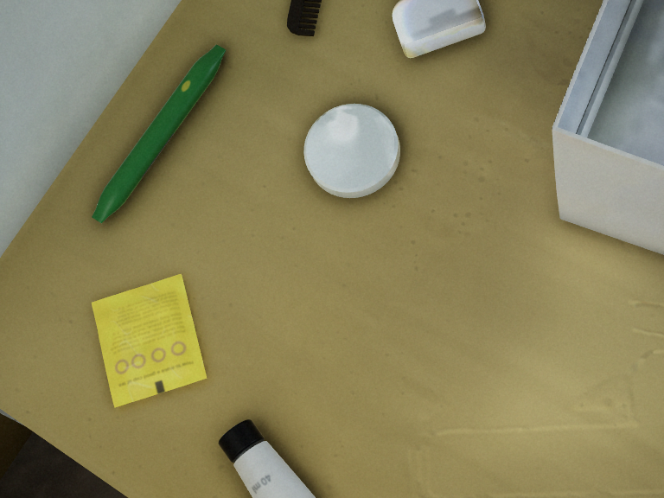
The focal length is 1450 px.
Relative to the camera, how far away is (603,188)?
85.5 cm

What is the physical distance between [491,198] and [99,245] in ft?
0.887

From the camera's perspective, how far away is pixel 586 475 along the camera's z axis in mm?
890

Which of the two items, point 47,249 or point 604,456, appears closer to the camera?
point 604,456

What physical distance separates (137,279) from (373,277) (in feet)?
0.534

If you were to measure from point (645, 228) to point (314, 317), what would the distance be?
221 mm

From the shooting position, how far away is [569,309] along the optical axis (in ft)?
3.035

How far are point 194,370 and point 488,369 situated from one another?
0.193 m

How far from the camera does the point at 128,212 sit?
3.299 ft

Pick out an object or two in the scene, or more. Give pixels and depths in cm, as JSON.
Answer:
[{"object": "white round tin", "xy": [353, 141], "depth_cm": 97.3}, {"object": "white tube", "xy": [246, 456], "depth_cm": 90.7}, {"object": "black comb", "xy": [295, 18], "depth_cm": 102.4}, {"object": "yellow packet", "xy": [143, 337], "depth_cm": 97.0}, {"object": "white box", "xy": [586, 188], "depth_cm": 86.7}, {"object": "green stick", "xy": [176, 105], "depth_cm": 100.7}]

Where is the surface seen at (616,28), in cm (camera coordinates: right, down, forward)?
(17.2, -13.3, 87.9)

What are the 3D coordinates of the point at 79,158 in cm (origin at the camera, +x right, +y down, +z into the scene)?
(-17.8, -6.4, 102.6)

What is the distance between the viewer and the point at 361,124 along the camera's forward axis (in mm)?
976

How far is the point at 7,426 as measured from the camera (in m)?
1.698

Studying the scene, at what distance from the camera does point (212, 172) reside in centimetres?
100.3

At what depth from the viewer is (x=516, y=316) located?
0.930 metres

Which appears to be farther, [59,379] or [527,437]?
[59,379]

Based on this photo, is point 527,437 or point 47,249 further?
point 47,249
